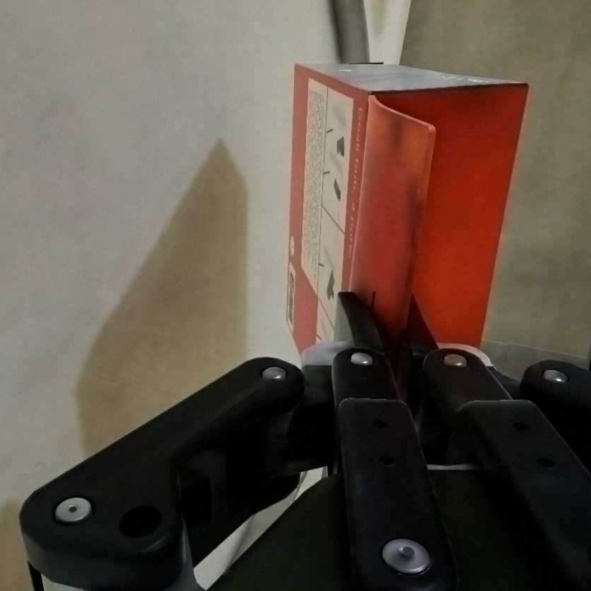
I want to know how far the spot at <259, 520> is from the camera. about 43.6 cm
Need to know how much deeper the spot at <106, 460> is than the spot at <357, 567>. about 2.2 cm
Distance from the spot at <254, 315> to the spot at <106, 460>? about 27.8 cm
